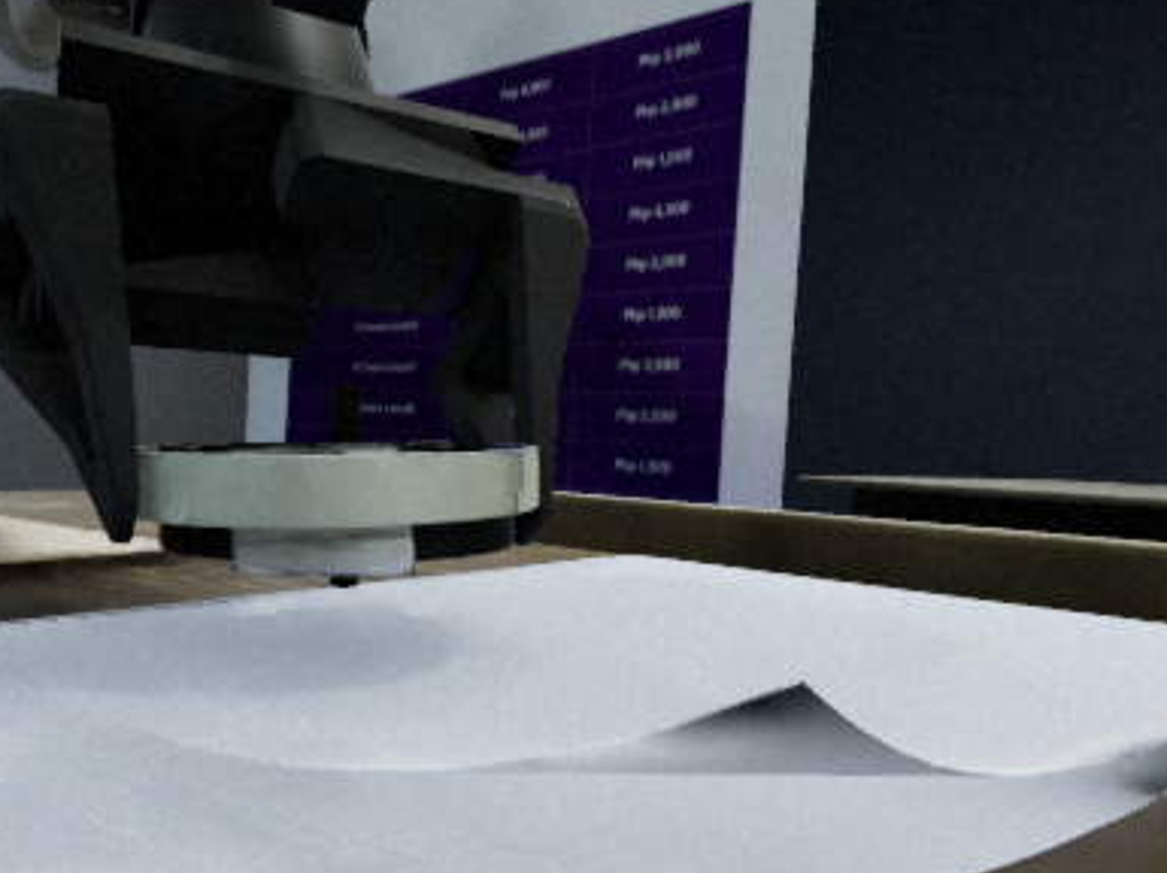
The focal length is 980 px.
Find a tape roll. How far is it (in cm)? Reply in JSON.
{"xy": [316, 516], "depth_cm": 16.8}
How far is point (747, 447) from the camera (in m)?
0.85
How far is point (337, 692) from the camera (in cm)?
17.4
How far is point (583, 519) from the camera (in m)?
0.54
